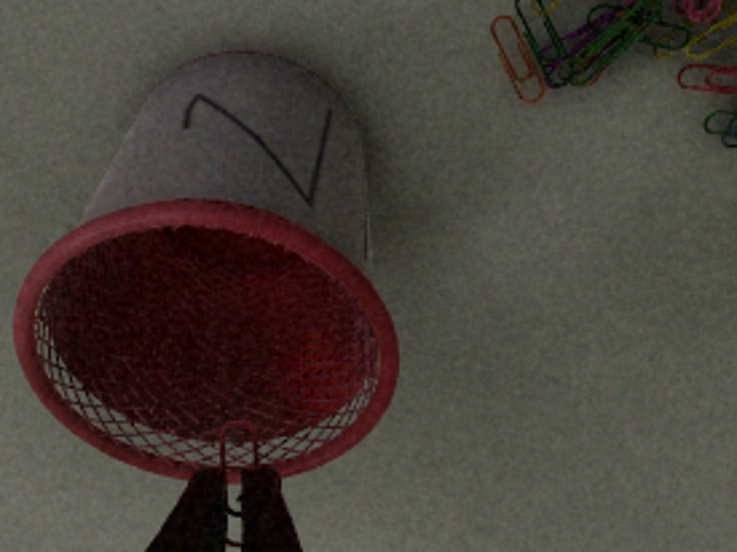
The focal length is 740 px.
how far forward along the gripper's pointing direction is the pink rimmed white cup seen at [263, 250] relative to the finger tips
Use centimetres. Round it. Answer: 13 cm
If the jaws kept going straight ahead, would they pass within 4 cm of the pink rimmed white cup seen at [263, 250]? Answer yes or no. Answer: yes
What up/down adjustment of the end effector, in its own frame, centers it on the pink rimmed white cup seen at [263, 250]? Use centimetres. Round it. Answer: down by 2 cm
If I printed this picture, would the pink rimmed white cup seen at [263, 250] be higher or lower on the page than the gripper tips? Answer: higher
